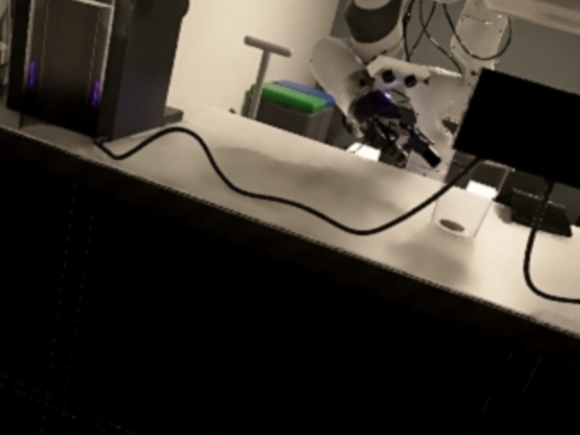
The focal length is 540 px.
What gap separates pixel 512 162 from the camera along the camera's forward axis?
0.548 m

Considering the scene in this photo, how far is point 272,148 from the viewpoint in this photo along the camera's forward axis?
1045mm

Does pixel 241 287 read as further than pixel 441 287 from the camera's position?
Yes

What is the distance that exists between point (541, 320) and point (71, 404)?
2.290ft

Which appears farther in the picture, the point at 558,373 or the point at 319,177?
the point at 319,177

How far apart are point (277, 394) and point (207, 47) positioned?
199.5 cm

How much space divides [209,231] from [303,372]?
227mm

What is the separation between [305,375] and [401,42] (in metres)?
0.634

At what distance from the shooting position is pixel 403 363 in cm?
68.0

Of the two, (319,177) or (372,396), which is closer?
(372,396)

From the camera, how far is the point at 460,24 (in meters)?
1.300

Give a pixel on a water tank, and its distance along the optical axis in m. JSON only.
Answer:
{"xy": [73, 66], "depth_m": 0.699}

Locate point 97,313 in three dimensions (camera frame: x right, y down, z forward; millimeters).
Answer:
(-280, 140, 790)

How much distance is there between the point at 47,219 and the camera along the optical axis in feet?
2.518

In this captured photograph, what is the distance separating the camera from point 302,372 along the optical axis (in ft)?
2.375

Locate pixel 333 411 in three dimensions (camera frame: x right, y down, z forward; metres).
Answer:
(0.058, 0.262, 0.728)

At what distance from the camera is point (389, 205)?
2.946ft

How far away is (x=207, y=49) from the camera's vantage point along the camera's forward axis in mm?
2434
